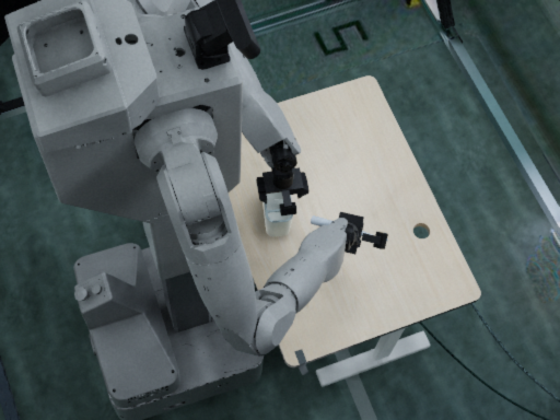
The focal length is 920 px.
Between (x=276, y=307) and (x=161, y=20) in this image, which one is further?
(x=276, y=307)

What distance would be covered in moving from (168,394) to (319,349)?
1.900 ft

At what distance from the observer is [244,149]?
9.154ft

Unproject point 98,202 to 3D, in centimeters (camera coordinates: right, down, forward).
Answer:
(-37.3, -1.5, 189.1)

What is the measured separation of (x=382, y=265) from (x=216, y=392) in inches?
29.59

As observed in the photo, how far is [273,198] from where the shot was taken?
8.934 ft

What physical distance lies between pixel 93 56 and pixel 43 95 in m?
0.117

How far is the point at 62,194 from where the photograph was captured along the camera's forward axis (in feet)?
5.928

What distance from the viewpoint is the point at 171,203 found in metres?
1.644

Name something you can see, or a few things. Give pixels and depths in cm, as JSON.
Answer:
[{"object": "toothbrush holder", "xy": [275, 229], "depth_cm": 261.2}]

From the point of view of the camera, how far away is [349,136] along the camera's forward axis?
2828 millimetres

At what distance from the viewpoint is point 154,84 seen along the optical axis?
5.196ft

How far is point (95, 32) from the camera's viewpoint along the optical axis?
153.2 centimetres

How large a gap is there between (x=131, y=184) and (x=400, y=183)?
3.673ft

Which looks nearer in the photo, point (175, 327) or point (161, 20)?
point (161, 20)

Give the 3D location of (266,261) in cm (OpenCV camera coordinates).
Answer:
(-3.9, 14.9, 264.0)

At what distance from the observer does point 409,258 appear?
2666mm

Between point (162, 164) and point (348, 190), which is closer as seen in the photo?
point (162, 164)
